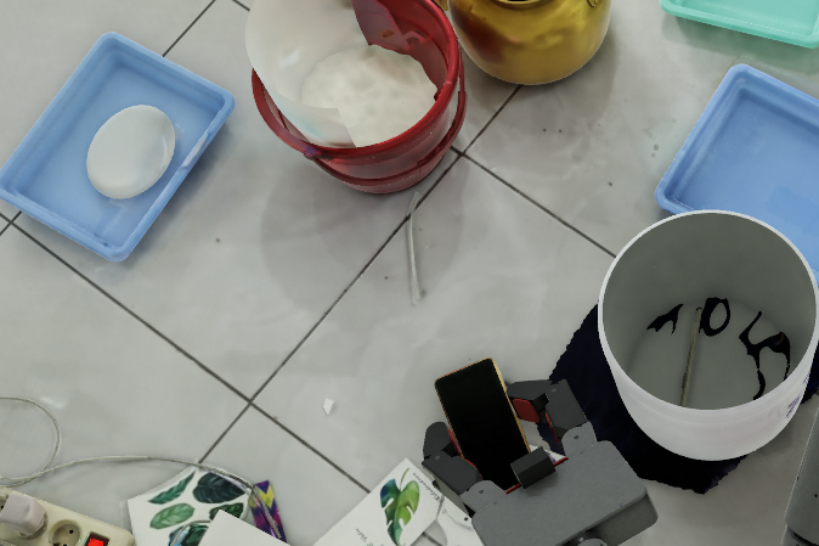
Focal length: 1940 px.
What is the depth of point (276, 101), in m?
2.24
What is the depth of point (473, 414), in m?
2.28
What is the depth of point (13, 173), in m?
2.46
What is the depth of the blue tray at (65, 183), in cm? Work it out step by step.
Actual span ≈ 26.5 cm
Opposite edges: (53, 228), (172, 62)
Apparent span = √((172 − 53)² + (228 − 62)²) = 204 px
Distance = focal length × actual span ÷ apparent span = 1940 × 26.5 ÷ 204 = 252.0 cm
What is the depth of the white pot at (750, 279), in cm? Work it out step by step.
Actual span ≈ 28.3 cm
Opposite edges: (709, 210), (709, 460)
Apparent span = 460 − 210 = 250 px
Distance = focal length × actual span ÷ apparent span = 1940 × 28.3 ÷ 250 = 219.6 cm
